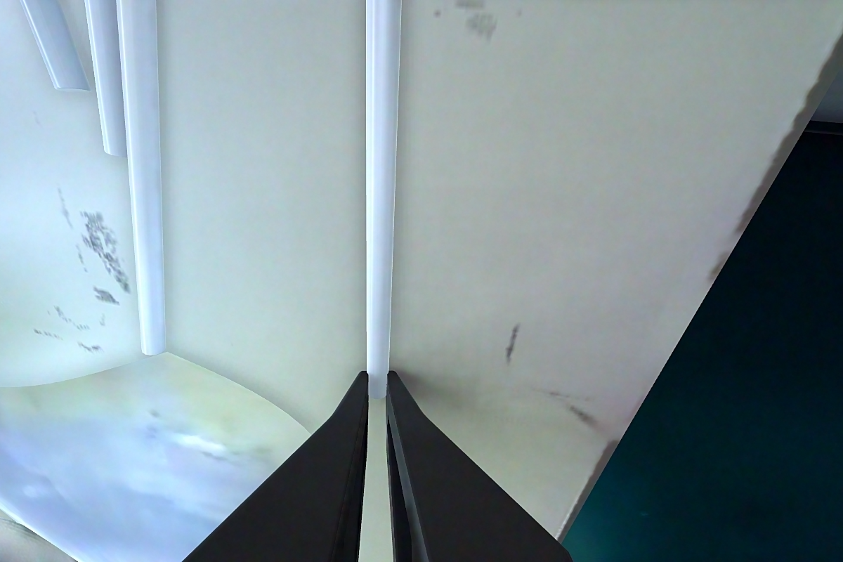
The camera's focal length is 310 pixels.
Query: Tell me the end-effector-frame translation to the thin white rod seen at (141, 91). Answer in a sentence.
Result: The gripper should go 61 mm left, 94 mm up and 11 mm forward.
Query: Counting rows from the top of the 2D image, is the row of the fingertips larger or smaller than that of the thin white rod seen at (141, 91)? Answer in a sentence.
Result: The row number is larger for the fingertips.
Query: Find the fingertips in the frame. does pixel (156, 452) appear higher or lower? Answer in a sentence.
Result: Pixel (156, 452) is lower in the frame.
